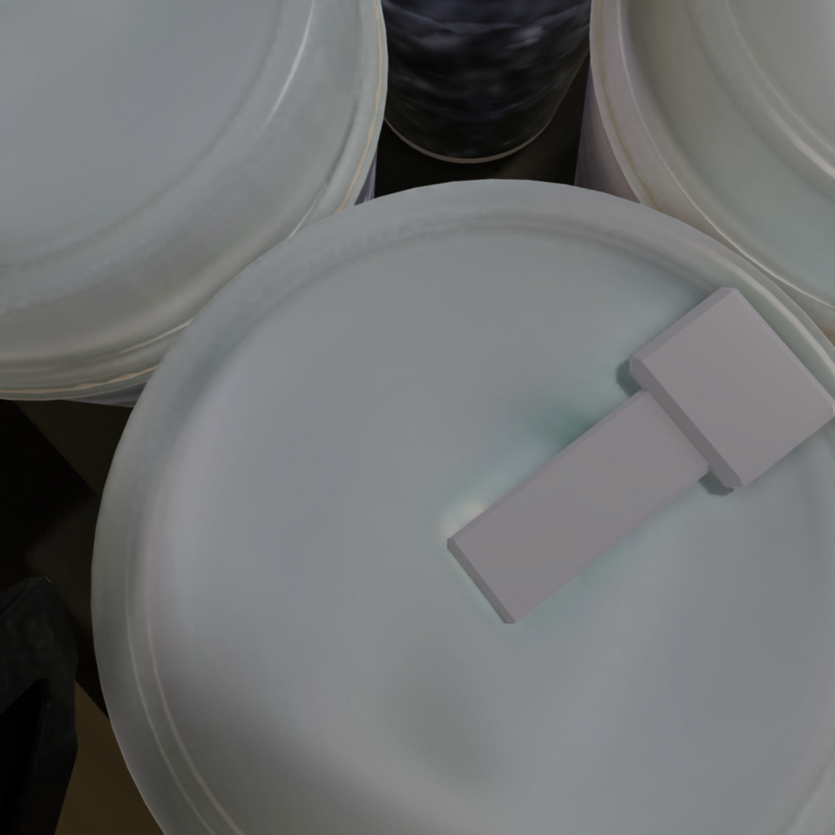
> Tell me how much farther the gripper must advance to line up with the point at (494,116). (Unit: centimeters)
14.1 centimeters.
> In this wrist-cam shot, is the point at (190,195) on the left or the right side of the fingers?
Left.
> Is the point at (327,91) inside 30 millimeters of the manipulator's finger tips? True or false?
False.
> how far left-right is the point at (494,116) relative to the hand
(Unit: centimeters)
Right 1.8 centimeters.
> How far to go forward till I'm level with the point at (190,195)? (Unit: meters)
0.011 meters.
